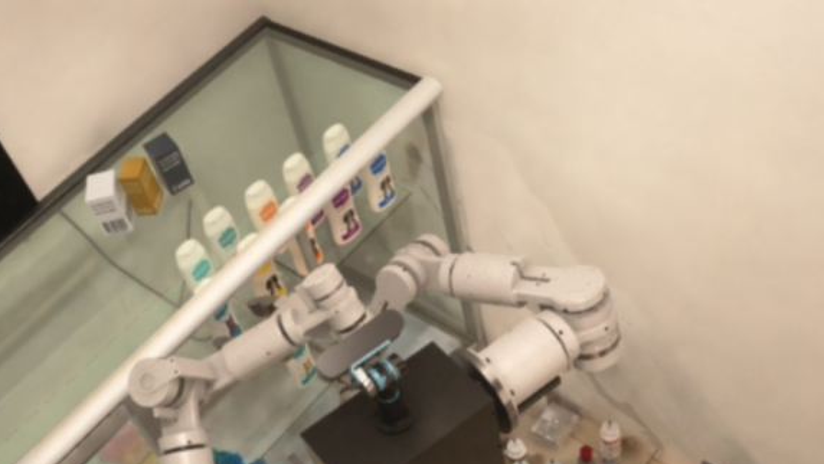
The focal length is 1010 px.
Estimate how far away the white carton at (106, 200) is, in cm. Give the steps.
Physical size ≈ 13.7 cm
Edges: (94, 174), (123, 234)
Size in pixels = √((123 − 94)² + (234 − 174)²) = 67 px
Distance = focal length × physical size / size in pixels = 1010 × 13.7 / 67 = 206.5 cm
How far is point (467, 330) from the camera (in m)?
2.932
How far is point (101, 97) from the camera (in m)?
2.267
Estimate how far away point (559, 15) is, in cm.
185.2
